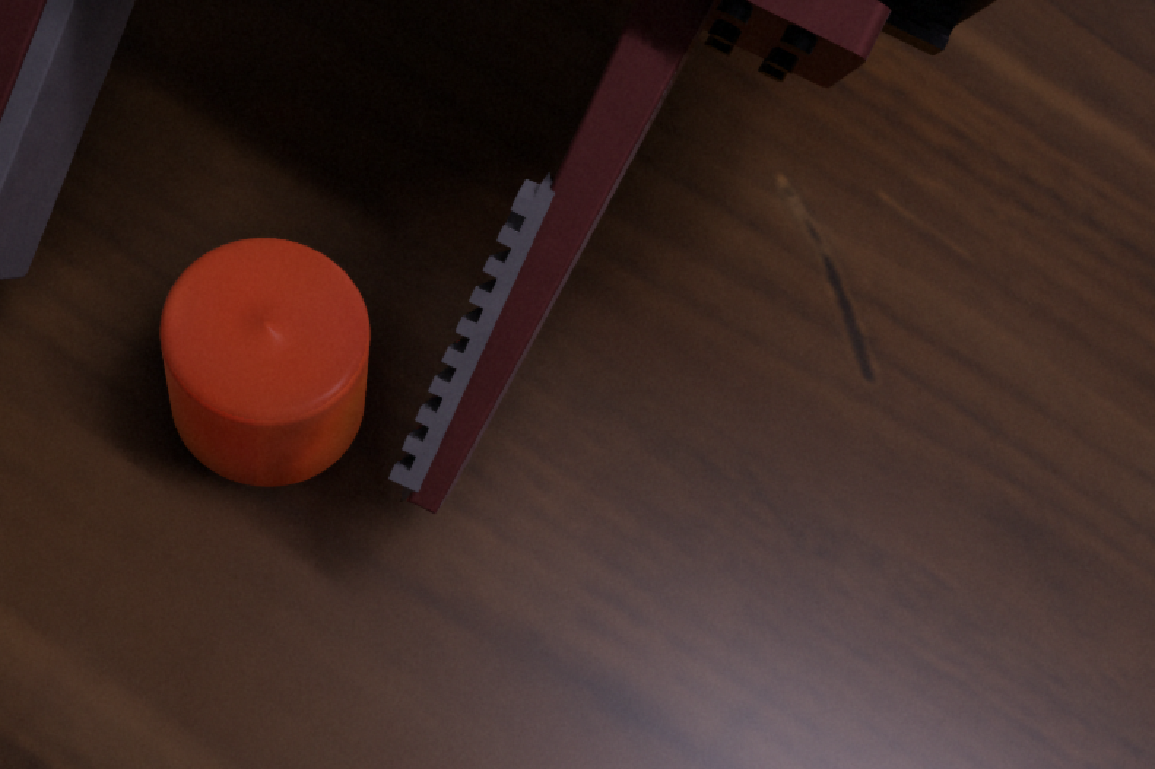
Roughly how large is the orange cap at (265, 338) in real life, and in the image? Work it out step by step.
Physical size: about 3.5 cm
Opposite edges: (249, 239), (290, 484)
Size in pixels = sqrt((290 - 249)^2 + (484 - 239)^2) = 248 px
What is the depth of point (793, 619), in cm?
21.7
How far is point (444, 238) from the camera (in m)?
0.226
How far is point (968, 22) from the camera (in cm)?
26.0
